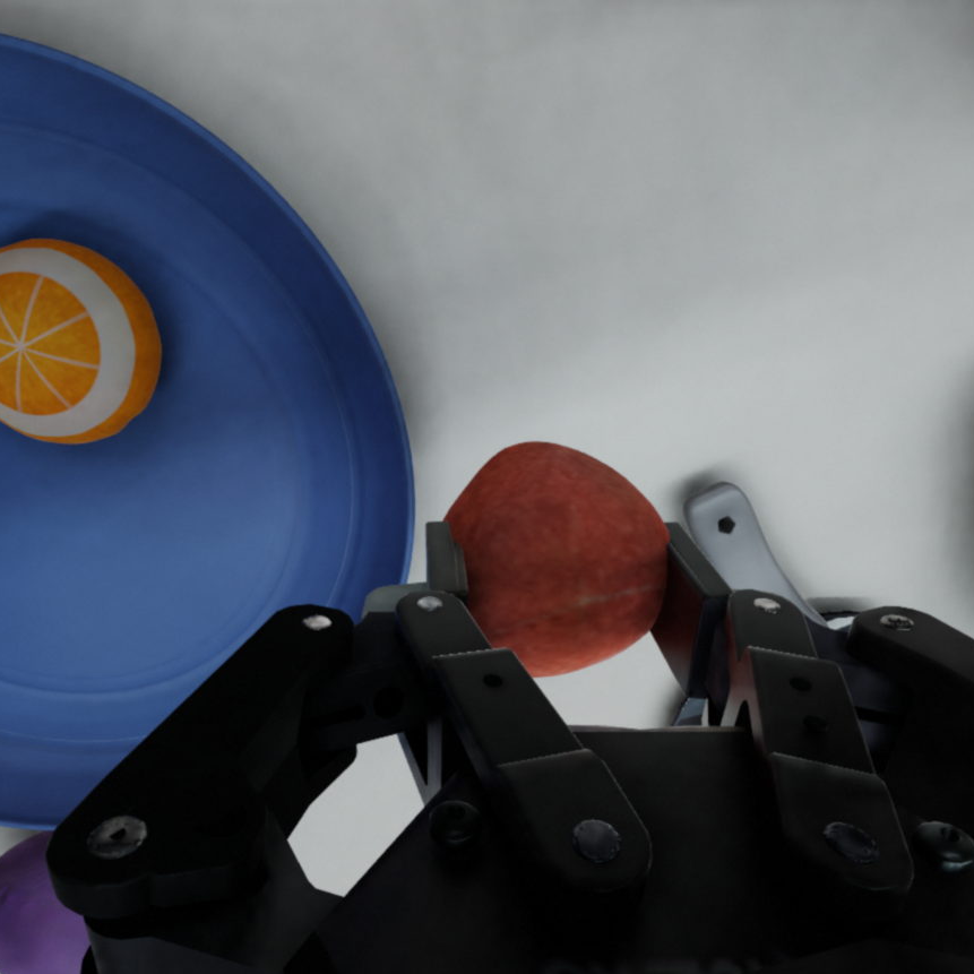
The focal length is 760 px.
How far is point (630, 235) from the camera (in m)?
0.24
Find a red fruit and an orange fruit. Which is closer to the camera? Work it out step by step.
Red fruit: pixel (598, 580), depth: about 14.4 cm
Orange fruit: pixel (59, 343), depth: about 20.5 cm
Comparison: 14.4 < 20.5
Answer: red fruit
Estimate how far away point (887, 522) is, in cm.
28.7
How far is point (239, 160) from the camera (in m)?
0.20
